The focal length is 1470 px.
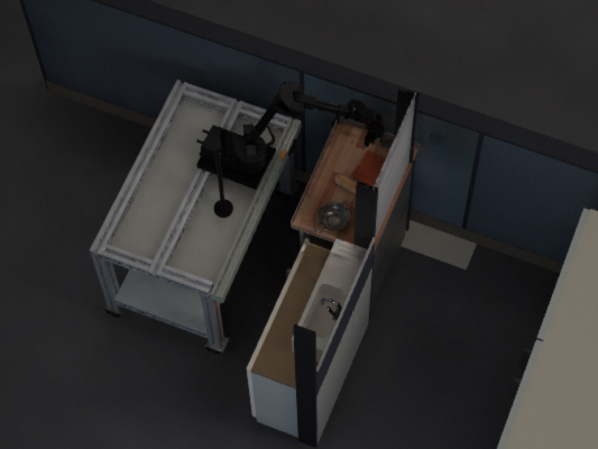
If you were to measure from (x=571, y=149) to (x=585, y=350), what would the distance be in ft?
2.106

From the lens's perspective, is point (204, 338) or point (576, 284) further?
point (204, 338)

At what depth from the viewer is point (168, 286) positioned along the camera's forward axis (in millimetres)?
4707

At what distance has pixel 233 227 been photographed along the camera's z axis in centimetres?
448.0

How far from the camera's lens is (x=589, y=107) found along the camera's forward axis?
521.3 cm

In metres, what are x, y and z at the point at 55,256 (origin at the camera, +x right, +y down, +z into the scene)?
(-0.823, 0.108, 4.973)

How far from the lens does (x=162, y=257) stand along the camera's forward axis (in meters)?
4.405

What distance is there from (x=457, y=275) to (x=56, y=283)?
1.344m

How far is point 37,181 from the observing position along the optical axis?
510.7cm

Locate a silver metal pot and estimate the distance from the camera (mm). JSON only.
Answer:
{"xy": [331, 211], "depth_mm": 4441}

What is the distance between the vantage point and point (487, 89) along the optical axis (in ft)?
17.235

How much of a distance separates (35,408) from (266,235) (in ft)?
3.151

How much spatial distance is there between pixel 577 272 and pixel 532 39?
1459mm

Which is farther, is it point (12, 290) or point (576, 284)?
point (12, 290)

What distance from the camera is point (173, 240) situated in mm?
4417

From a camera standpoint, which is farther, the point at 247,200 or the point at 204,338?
the point at 204,338

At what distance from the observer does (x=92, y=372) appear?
15.682 feet

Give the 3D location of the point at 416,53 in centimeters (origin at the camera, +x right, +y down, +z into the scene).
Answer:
(42.8, -62.2, 532.7)
